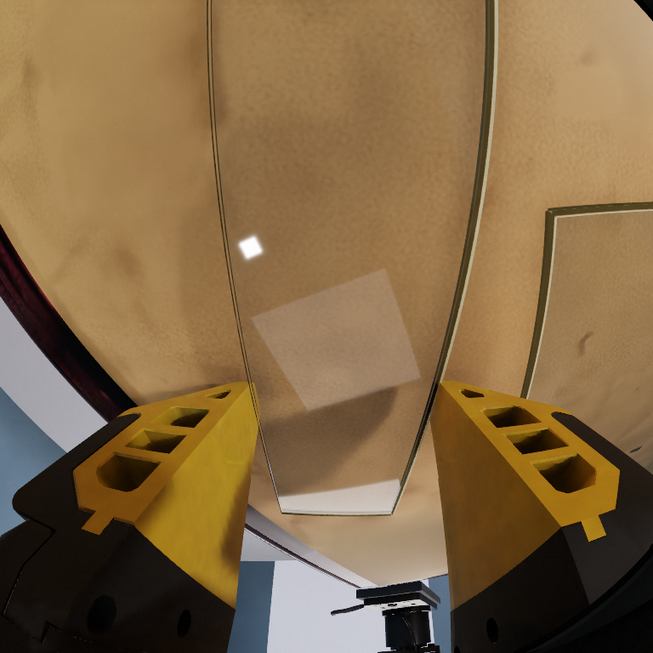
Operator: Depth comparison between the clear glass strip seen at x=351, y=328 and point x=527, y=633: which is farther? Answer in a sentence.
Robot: Given the clear glass strip seen at x=351, y=328 and point x=527, y=633, the farther one from the lens is the clear glass strip seen at x=351, y=328.
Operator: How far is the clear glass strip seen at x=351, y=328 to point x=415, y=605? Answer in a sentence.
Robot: The estimated distance from point x=415, y=605 to the clear glass strip seen at x=351, y=328 is 46.2 cm.
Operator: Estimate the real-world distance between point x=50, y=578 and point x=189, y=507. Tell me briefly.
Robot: The Euclidean distance from point x=50, y=578 to point x=189, y=507 measures 3.1 cm.
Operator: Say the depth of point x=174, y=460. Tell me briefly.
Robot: The camera depth at point x=174, y=460 is 5.2 cm.
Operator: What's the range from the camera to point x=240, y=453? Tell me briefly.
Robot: The camera sees point x=240, y=453 at a depth of 8.1 cm.
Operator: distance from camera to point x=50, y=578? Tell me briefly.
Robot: The image puts point x=50, y=578 at a depth of 2.2 cm.
